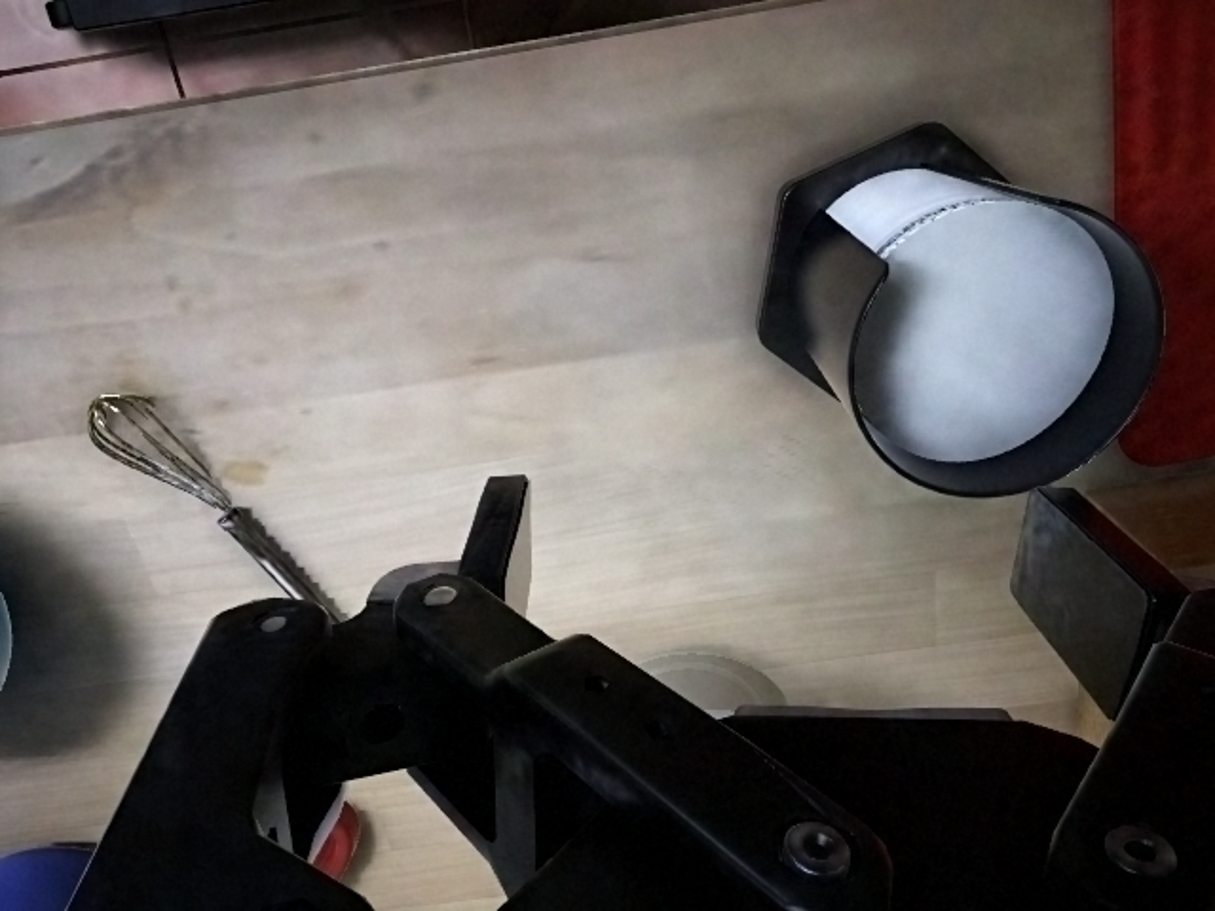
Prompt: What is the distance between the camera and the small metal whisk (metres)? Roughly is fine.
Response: 0.31m

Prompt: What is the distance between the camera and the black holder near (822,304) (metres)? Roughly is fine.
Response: 0.23m

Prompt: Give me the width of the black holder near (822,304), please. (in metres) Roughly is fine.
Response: 0.08m

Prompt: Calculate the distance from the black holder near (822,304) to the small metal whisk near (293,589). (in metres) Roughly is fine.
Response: 0.20m

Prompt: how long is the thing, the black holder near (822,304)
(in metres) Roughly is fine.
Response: 0.11m

